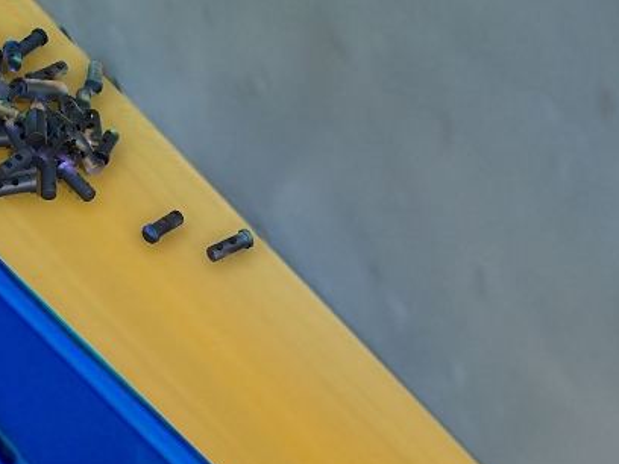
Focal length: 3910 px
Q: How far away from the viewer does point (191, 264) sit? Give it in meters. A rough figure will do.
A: 1.5 metres.
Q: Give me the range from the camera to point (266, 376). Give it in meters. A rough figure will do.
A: 1.4 metres.
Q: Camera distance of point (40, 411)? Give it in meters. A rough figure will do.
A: 1.4 metres.
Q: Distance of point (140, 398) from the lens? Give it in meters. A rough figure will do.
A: 1.3 metres.
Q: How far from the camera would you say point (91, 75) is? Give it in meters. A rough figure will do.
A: 1.6 metres.
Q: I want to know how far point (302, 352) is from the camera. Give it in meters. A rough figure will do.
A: 1.5 metres.
